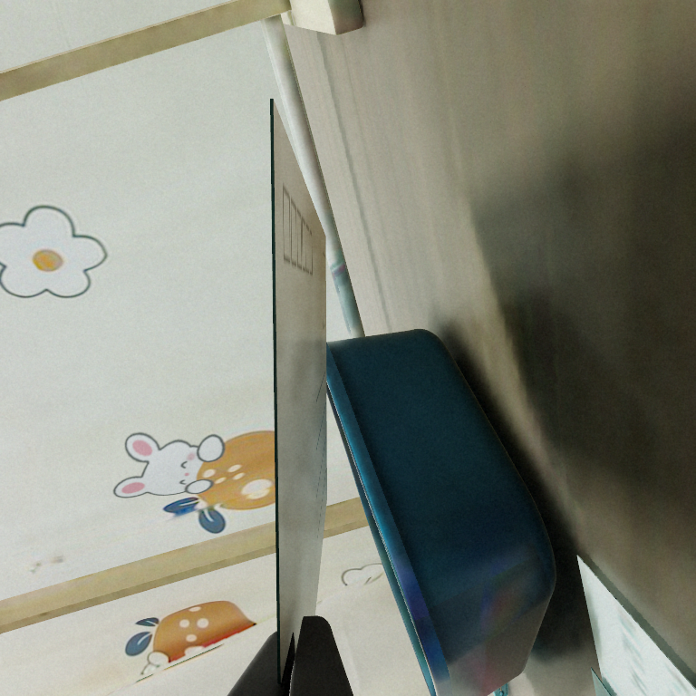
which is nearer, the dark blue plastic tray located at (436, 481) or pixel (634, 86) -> Pixel (634, 86).
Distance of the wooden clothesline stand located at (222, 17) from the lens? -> 319 millimetres.
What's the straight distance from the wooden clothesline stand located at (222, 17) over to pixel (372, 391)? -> 221 millimetres.
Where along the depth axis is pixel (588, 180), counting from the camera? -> 128 millimetres.
